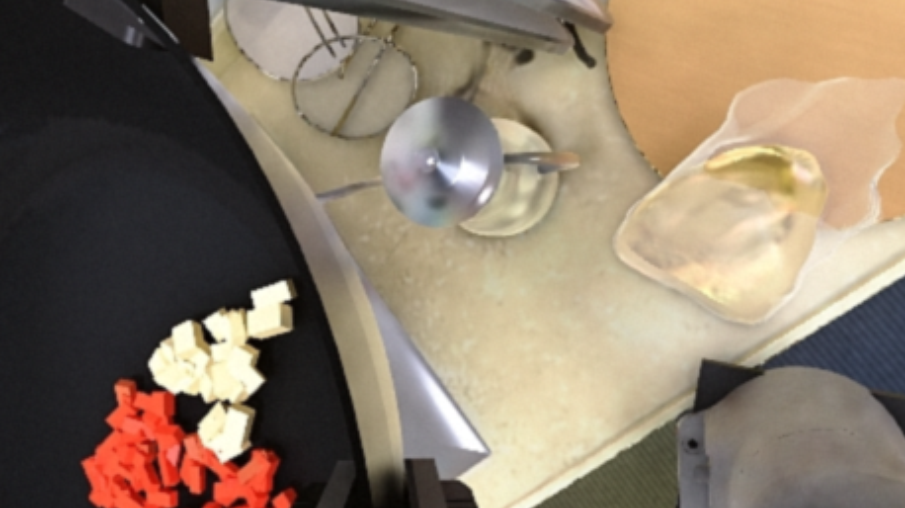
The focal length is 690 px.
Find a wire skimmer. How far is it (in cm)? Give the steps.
Location: (388, 74)
Opposite edges: (322, 132), (367, 35)
Span in pixels = sqrt((367 - 322)^2 + (132 - 35)^2) = 107 px
Actual span: about 11.1 cm
Distance from the camera = focal length * actual span / span in pixels = 690 * 11.1 / 107 = 71.6 cm
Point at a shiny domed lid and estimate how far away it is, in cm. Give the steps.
Location: (423, 157)
Opposite edges: (441, 96), (441, 226)
Span in pixels = 226 - 96 = 130 px
Actual span: about 9.2 cm
Distance from the camera = focal length * actual span / span in pixels = 690 * 9.2 / 130 = 48.8 cm
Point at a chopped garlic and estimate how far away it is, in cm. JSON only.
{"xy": [232, 370], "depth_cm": 20.3}
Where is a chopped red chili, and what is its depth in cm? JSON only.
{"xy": [253, 479], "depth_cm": 21.0}
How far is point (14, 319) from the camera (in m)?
0.268
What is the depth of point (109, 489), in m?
0.238
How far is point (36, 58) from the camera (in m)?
0.213
